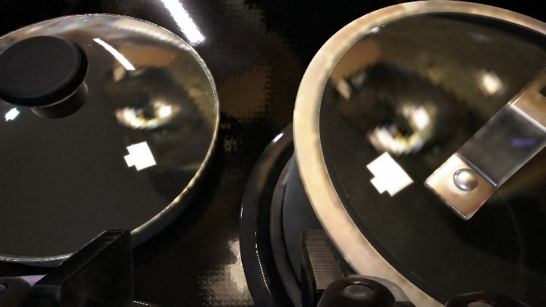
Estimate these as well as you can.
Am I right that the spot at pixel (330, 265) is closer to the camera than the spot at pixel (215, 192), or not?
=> yes
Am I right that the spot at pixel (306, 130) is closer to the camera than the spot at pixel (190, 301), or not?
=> yes
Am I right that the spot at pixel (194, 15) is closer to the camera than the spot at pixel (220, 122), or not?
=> no
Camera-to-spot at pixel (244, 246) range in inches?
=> 9.9 in
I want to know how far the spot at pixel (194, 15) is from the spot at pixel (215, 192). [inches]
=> 7.5 in
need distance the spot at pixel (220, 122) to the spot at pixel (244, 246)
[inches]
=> 4.2 in
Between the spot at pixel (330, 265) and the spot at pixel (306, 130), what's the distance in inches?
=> 3.1 in
